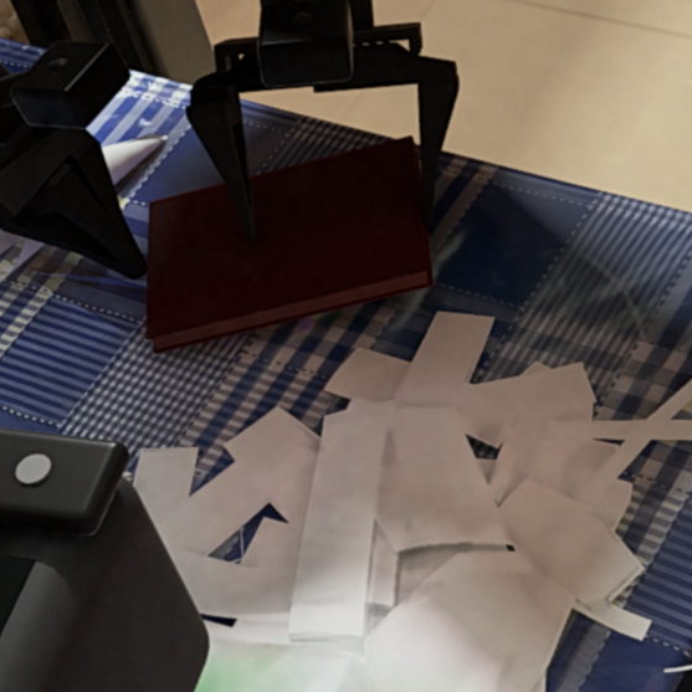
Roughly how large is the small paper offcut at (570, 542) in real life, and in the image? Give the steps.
Real size ≈ 7.0 cm
Edge pixels: (508, 496), (627, 585)
Size in the image = √((627 - 508)² + (585 - 496)²) = 149 px
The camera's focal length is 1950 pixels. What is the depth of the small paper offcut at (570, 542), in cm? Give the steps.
Distance = focal length · real size / size in the image = 1950 · 7.0 / 149 = 91.6 cm
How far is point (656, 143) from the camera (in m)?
2.106
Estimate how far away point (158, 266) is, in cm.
103.1
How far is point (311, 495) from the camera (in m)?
0.924
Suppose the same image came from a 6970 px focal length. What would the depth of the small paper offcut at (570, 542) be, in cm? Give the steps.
Distance = focal length · real size / size in the image = 6970 · 7.0 / 149 = 327.4 cm
